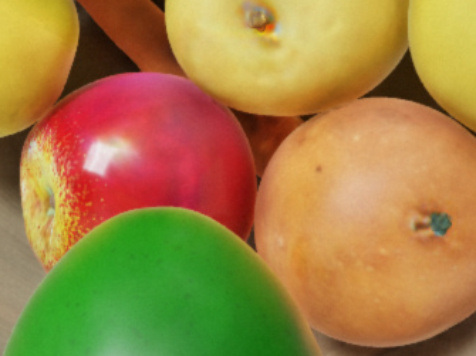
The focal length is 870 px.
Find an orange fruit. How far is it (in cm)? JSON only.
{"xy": [350, 216], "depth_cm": 23.9}
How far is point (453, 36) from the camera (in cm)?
23.7
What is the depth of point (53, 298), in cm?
15.5
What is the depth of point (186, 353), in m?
0.141
